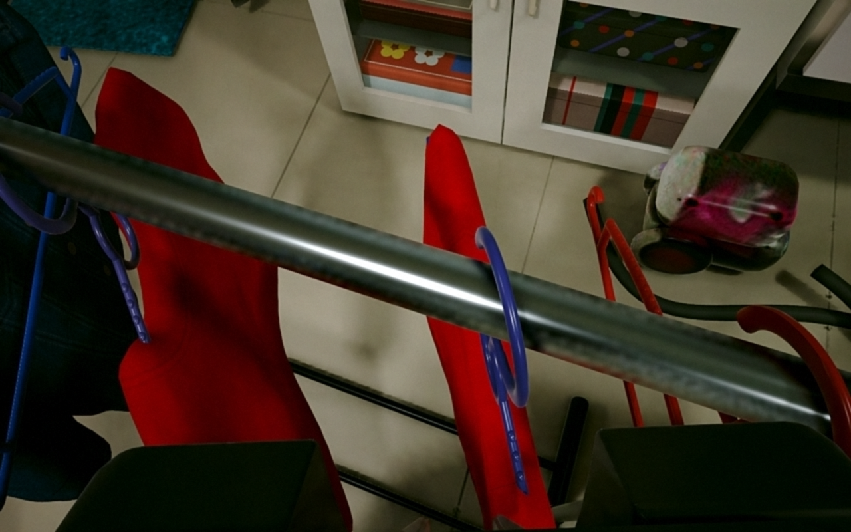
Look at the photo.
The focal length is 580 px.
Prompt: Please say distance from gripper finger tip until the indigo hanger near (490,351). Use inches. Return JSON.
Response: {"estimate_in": 4.0}

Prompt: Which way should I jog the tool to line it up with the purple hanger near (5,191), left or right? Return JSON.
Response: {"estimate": "left"}

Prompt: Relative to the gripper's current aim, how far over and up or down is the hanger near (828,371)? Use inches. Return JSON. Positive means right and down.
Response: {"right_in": 3.9, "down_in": -1.5}

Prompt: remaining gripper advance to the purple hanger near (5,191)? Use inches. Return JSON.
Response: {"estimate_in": 4.0}

